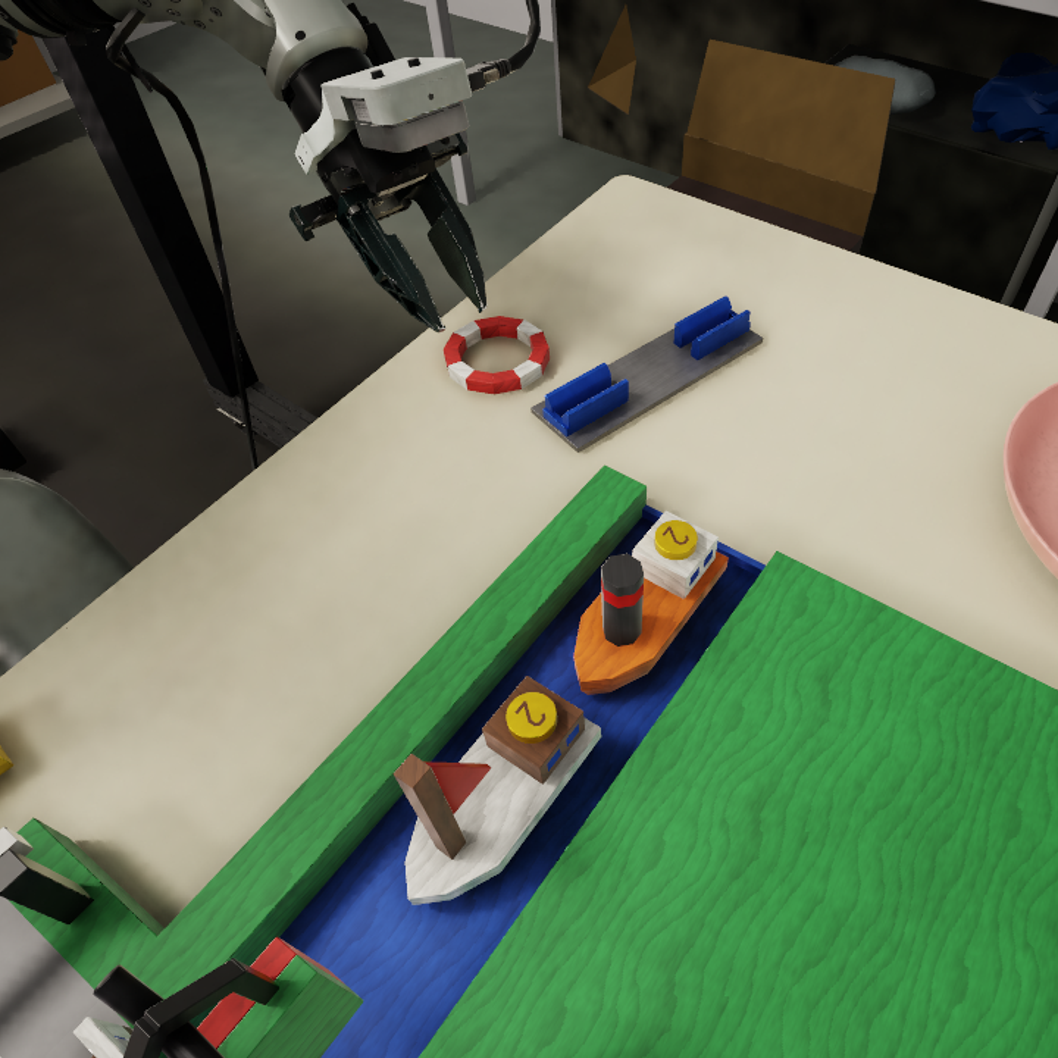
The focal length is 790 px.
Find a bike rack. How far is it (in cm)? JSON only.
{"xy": [585, 415], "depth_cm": 44.6}
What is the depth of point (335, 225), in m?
2.021
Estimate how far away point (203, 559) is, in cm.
40.1
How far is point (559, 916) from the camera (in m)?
0.275
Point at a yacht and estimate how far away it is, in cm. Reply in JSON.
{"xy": [490, 811], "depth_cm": 29.9}
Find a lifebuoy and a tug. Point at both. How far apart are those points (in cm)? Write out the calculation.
Lifebuoy: at (468, 337), depth ~ 49.5 cm
Tug: at (616, 653), depth ~ 34.0 cm
Difference across the image ~ 20.2 cm
Depth difference = 49.5 - 34.0 = 15.5 cm
Distance = sqrt(difference across the image**2 + depth difference**2) = sqrt(20.2**2 + 15.5**2) = 25.5 cm
